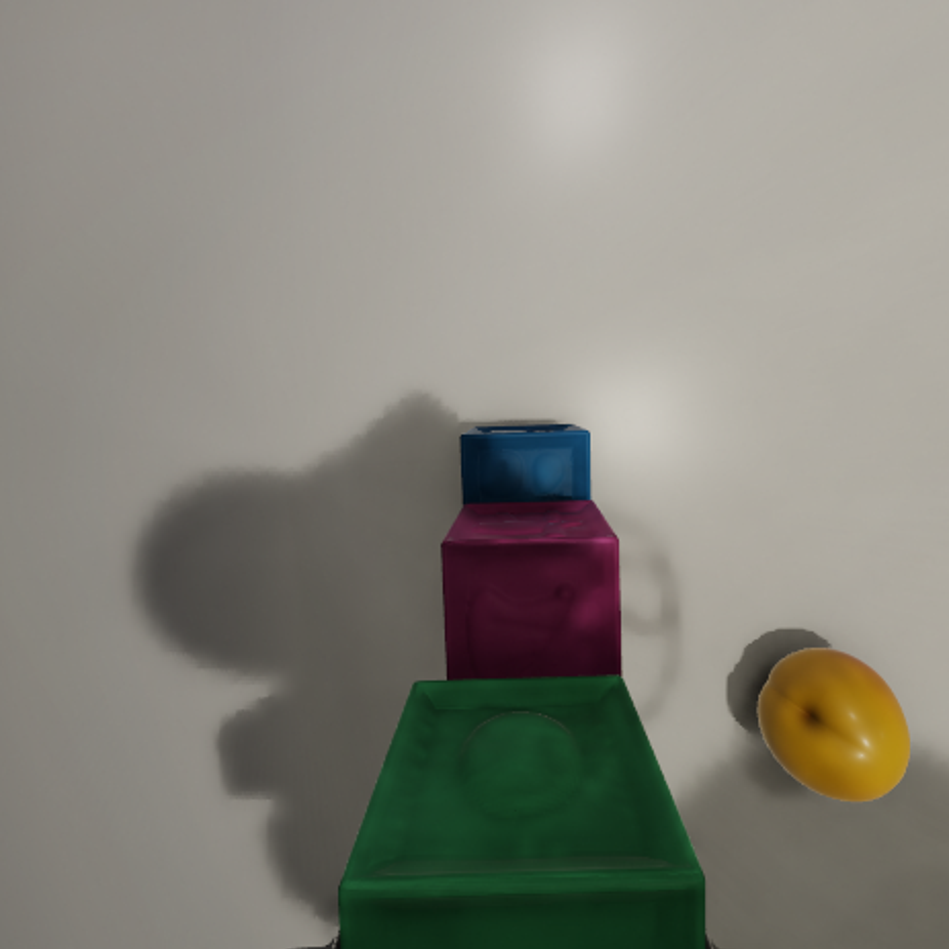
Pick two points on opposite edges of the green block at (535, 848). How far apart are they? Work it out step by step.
True size ≈ 5.4 cm
Edge pixels: (352, 848), (692, 848)
Size in the image = 692 − 352 = 340 px
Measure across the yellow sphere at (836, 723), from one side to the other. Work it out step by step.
True size ≈ 6.0 cm
Edge pixels: (788, 772), (882, 678)
Size in the image = √((882 − 788)² + (772 − 678)²) = 133 px
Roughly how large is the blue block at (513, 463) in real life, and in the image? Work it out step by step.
True size ≈ 5.3 cm
Edge pixels: (461, 465), (589, 461)
Size in the image = √((589 − 461)² + (465 − 461)²) = 128 px
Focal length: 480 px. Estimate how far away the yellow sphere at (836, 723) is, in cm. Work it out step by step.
Depth = focal length × true size ÷ size in the image = 480 × 6.0 ÷ 133 = 21.7 cm
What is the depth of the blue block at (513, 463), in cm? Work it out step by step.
Depth = focal length × true size ÷ size in the image = 480 × 5.3 ÷ 128 = 19.9 cm
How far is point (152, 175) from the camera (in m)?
0.243
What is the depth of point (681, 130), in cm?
23.6
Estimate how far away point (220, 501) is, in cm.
25.3
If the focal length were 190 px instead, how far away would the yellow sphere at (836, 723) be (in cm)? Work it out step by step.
Depth = focal length × true size ÷ size in the image = 190 × 6.0 ÷ 133 = 8.6 cm
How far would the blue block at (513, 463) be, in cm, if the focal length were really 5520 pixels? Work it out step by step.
Depth = focal length × true size ÷ size in the image = 5520 × 5.3 ÷ 128 = 228.6 cm
